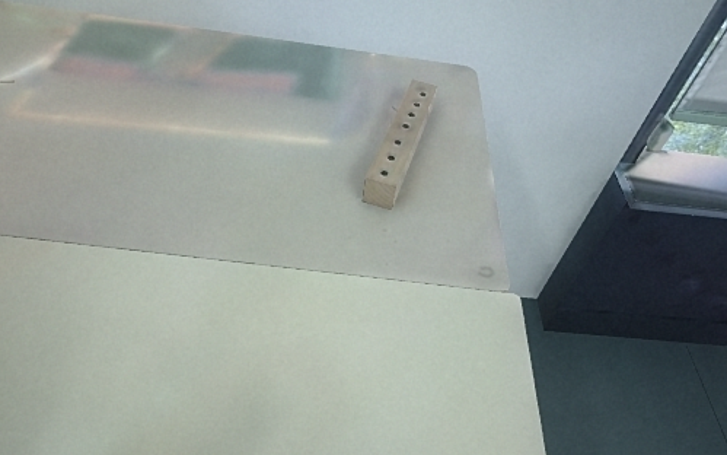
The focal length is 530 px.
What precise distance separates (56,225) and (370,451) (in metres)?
0.339

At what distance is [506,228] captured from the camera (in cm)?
126.2

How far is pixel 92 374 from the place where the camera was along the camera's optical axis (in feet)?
1.280

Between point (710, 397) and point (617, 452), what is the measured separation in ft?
1.088

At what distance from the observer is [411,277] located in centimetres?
48.1

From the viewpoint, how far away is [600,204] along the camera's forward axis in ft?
3.809

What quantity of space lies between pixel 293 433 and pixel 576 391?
1103 millimetres

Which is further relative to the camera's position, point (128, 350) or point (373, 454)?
point (128, 350)

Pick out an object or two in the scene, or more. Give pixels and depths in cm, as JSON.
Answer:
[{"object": "wooden block", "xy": [391, 161], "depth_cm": 53.8}]

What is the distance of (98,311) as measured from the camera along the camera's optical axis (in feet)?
1.397

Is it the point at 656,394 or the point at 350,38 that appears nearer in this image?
the point at 350,38

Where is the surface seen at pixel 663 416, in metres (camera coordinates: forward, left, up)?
(1.260, -0.729, -0.459)

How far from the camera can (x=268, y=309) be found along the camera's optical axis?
0.443 metres

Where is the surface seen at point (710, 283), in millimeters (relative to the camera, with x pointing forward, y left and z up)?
(1240, -825, -134)

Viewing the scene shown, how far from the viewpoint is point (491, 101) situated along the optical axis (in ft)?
3.312

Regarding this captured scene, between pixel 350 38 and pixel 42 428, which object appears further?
pixel 350 38

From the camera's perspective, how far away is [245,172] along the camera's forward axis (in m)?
0.552

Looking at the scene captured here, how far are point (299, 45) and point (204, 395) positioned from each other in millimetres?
507
